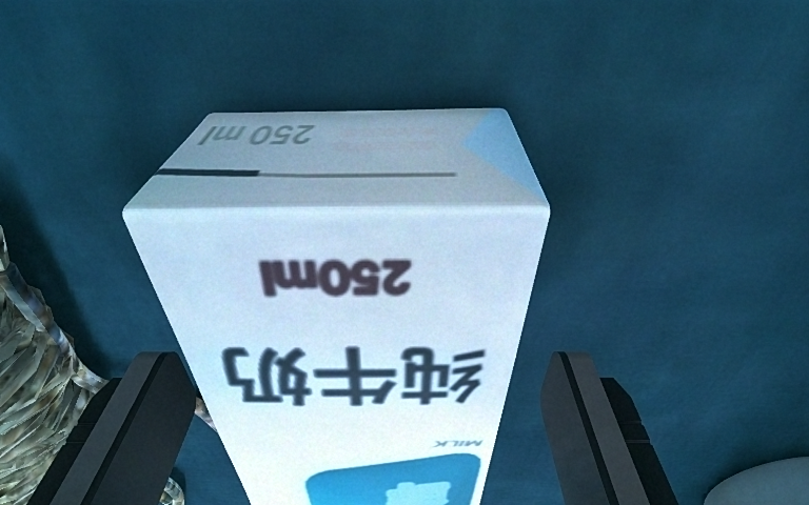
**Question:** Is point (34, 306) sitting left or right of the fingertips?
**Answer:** Left

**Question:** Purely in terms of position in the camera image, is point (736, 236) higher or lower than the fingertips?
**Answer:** Higher

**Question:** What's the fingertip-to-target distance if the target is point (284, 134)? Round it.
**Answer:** Approximately 2 inches

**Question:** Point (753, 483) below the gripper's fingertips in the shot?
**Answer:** Yes

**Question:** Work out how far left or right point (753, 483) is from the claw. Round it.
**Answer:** Right: 6 inches

